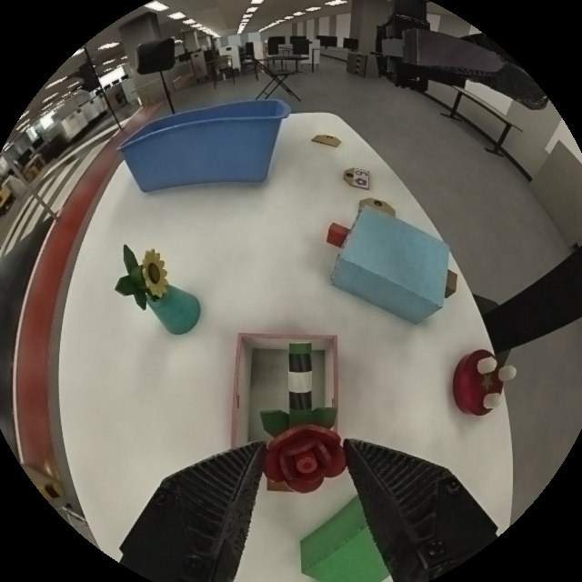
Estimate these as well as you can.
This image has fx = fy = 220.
the vase offset from gripper (L/R) - Left by 108 millimeters
gripper-frame in-plane fingertip move to the sunflower - Left by 118 millimeters, up by 83 millimeters
fingertip move to the purple flower tag located at (x=356, y=179) (L/R, U/D, F/B) - Right by 97 millimeters, up by 253 millimeters, forward by 218 millimeters
